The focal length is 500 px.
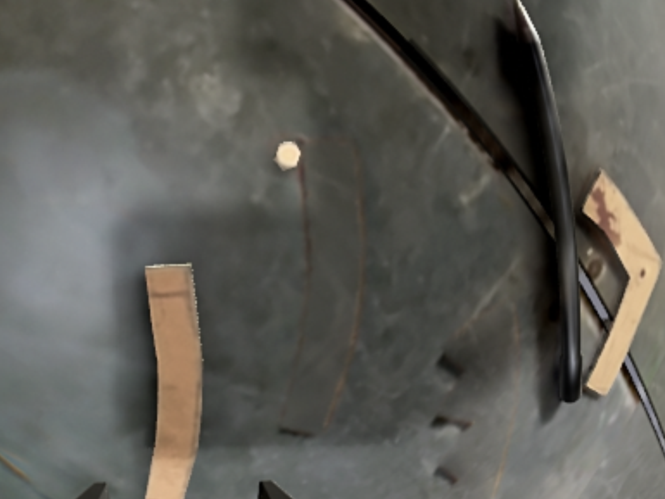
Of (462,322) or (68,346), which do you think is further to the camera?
(462,322)

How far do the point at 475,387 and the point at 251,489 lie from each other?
0.276 feet

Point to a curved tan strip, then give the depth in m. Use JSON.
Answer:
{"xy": [166, 472], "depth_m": 0.138}

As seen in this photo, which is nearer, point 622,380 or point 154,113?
point 154,113

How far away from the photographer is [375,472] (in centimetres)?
16.2

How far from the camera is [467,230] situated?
150mm

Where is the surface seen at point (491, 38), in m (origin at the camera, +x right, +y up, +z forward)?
(0.051, 0.063, 0.139)

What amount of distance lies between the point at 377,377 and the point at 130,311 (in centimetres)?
7.8

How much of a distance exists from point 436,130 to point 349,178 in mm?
30

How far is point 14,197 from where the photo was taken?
0.112 m

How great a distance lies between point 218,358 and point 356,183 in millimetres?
63

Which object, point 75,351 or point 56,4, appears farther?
point 75,351

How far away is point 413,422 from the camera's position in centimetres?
16.1

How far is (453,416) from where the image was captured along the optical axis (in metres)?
0.165

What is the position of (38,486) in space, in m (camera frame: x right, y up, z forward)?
(-0.094, -0.079, 0.131)

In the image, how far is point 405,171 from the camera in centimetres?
14.0

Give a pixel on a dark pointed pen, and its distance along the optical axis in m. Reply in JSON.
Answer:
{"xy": [543, 102], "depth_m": 0.140}

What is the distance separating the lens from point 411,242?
0.145 m

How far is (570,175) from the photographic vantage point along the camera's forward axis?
15.7 cm
